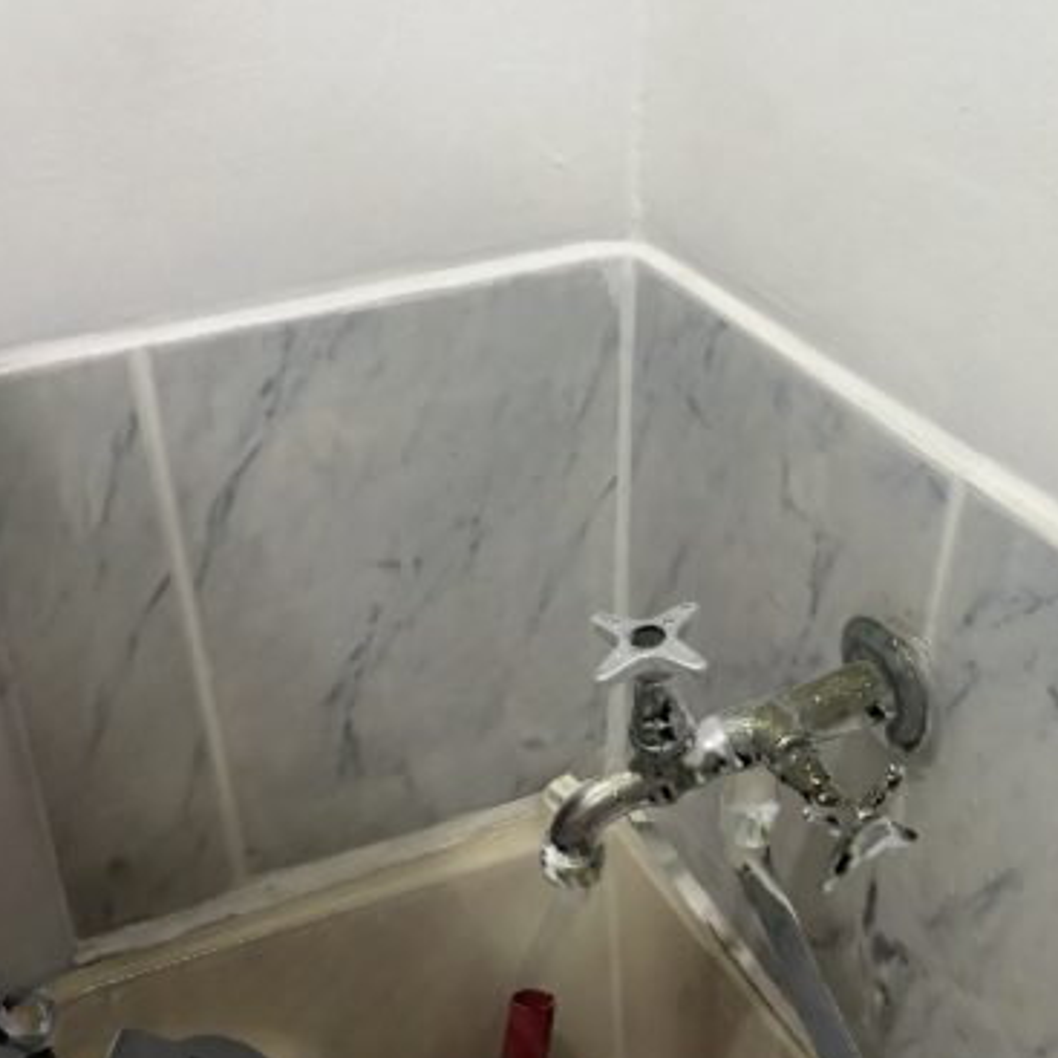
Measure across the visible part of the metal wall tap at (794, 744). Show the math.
Actual span ≈ 14.9 cm
Opposite edges: (556, 813), (931, 706)
Span in pixels = √((931 − 556)² + (813 − 706)²) = 390 px
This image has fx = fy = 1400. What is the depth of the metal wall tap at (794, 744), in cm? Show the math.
Depth = focal length × actual span ÷ span in pixels = 1400 × 14.9 ÷ 390 = 53.5 cm
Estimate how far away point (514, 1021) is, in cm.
82.3
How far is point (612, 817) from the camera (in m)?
0.53
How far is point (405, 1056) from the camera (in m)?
0.88
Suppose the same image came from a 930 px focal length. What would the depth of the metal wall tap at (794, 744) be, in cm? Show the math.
Depth = focal length × actual span ÷ span in pixels = 930 × 14.9 ÷ 390 = 35.5 cm
